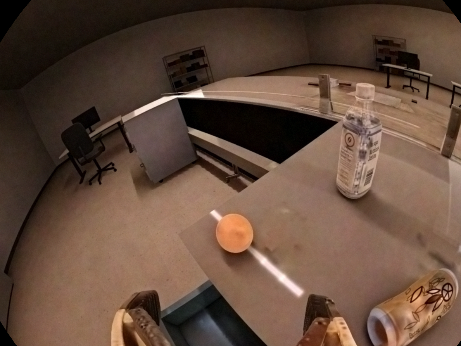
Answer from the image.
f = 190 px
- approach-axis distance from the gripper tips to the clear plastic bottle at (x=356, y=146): 4 inches
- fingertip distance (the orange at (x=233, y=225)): 5 inches
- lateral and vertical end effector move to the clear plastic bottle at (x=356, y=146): Right by 7 inches, up by 6 inches
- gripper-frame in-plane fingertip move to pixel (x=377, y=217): Right by 10 inches, up by 2 inches
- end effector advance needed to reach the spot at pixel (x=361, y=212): 6 inches
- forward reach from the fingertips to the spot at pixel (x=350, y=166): 5 inches
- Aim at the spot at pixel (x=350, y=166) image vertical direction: Up
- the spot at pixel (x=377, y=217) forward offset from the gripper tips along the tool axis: 5 inches
